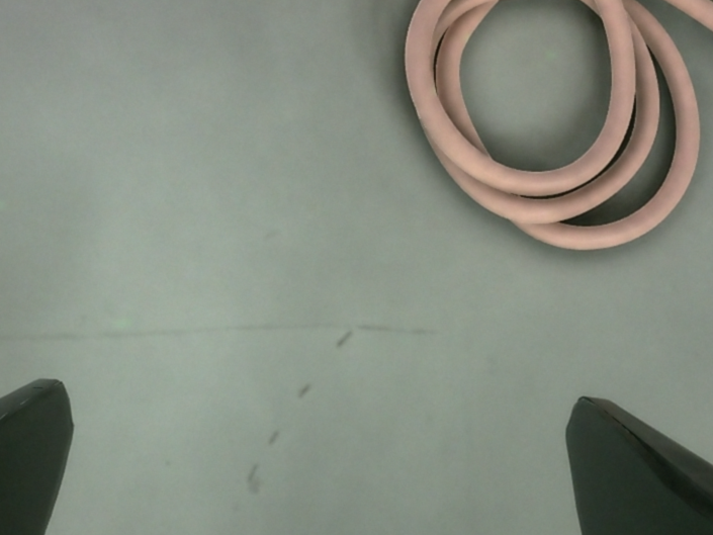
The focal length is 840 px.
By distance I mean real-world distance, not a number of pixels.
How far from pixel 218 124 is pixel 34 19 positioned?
61 mm

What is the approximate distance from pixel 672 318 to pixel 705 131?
70 millimetres

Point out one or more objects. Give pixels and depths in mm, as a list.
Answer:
- pink coiled cable (630, 70): 276 mm

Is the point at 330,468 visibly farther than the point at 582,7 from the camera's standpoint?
No

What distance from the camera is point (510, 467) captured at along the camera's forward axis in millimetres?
254

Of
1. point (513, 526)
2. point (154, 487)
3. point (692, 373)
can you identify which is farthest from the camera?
point (692, 373)

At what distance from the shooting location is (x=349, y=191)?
259 millimetres

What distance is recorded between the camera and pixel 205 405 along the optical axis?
235 millimetres

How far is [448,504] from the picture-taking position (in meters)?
0.247

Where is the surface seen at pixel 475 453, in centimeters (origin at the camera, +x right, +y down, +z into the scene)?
(3.6, 5.6, 25.2)

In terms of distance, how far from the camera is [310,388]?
24.4 cm

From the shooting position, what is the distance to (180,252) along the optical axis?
24.2 centimetres

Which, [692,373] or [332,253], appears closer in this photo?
[332,253]

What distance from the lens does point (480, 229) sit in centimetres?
26.8

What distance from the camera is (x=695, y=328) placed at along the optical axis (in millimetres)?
280

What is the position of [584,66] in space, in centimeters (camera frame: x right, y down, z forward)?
(7.9, -7.0, 29.0)

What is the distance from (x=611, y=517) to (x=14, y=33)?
208 mm
